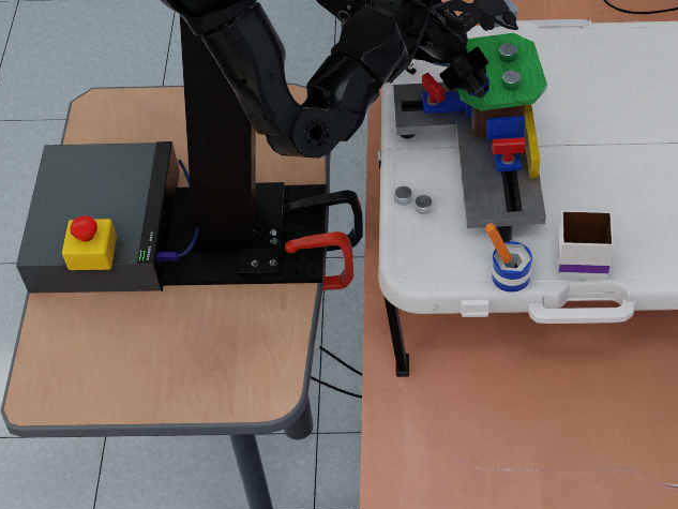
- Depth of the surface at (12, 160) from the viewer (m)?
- 3.15 metres
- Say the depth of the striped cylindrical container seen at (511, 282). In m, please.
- 1.64 metres
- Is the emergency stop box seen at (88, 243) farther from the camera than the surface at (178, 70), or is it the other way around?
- the surface at (178, 70)
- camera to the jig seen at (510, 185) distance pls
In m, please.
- 1.70 metres
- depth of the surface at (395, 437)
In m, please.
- 1.79 metres
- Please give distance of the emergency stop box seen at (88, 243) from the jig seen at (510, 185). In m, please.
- 0.63 metres
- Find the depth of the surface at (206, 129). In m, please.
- 1.74 metres
